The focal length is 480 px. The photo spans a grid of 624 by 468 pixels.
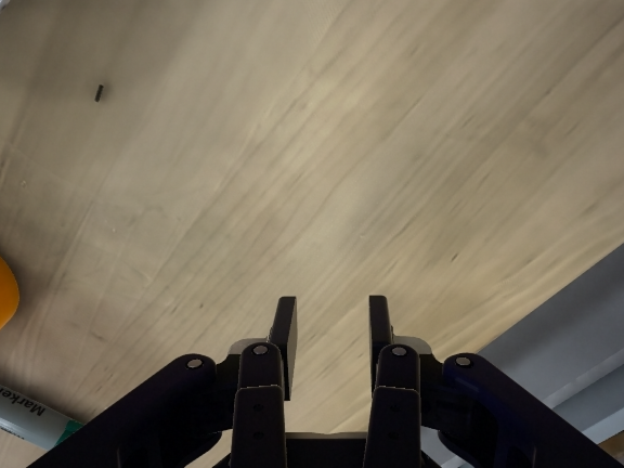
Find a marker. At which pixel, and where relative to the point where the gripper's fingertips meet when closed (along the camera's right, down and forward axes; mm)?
(36, 425), offset (-169, 78, 101)

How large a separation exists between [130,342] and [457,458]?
10.66 inches

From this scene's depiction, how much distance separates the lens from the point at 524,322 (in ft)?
1.312

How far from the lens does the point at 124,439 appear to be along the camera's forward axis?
0.117 m

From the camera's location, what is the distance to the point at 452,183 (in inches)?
7.77

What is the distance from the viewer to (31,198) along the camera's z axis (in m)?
0.232

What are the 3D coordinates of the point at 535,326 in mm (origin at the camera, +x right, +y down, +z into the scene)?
(184, 76, 386)

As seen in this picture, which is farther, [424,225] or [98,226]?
[98,226]

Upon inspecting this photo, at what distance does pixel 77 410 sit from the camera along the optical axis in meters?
0.307

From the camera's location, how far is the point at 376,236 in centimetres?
21.5

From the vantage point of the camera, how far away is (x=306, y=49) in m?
0.180

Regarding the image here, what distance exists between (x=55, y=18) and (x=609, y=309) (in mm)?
366

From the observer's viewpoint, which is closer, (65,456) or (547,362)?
(65,456)

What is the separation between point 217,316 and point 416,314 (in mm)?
102

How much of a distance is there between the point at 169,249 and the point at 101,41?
9.4 centimetres

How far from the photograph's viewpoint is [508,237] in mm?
206

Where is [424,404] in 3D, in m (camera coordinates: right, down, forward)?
(0.033, 0.050, 0.140)
